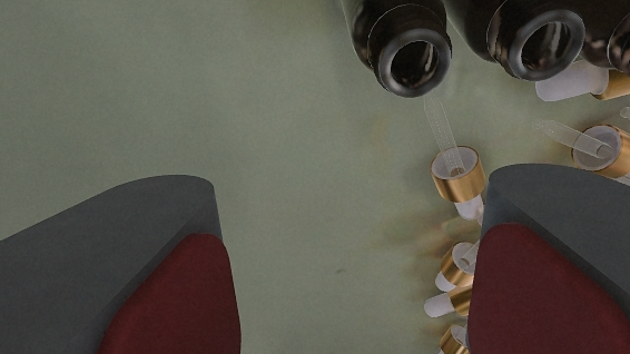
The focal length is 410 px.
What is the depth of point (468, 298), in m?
0.229
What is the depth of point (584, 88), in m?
0.143
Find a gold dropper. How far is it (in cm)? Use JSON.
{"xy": [620, 154], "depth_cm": 15.8}
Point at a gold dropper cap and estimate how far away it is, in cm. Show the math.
Pixel: (465, 174)
Endpoints: (431, 162), (472, 148)
Size in pixels = sqrt((472 - 431)^2 + (162 - 148)^2) = 43 px
Actual size: about 1.7 cm
Depth = focal length * actual size / size in pixels = 410 * 1.7 / 43 = 16.2 cm
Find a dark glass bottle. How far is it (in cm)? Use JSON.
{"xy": [397, 33], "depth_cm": 8.5}
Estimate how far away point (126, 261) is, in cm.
4.9
